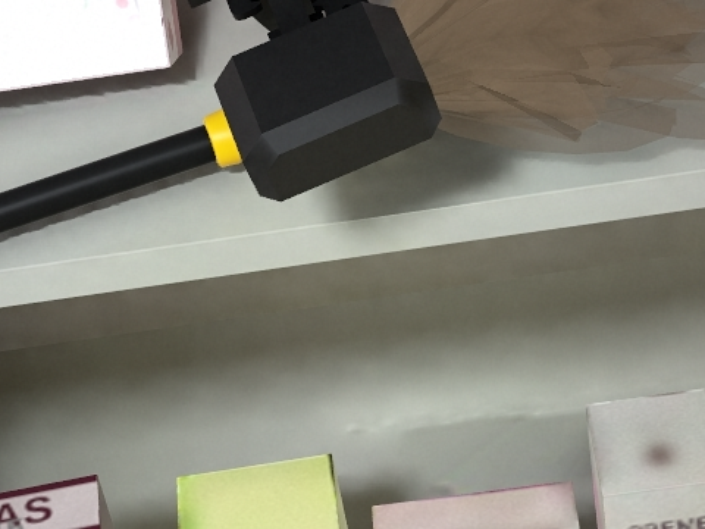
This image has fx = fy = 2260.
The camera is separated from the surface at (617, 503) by 95.6 centimeters.
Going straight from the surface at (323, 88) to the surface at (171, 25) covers 18.1 centimeters.
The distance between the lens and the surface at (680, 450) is 96.5 centimeters.
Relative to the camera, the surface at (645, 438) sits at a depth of 97.3 centimeters.
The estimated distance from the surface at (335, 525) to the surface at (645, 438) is 13.9 centimeters.
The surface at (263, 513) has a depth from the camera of 98.3 centimeters.
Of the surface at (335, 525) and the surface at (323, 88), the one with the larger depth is the surface at (335, 525).
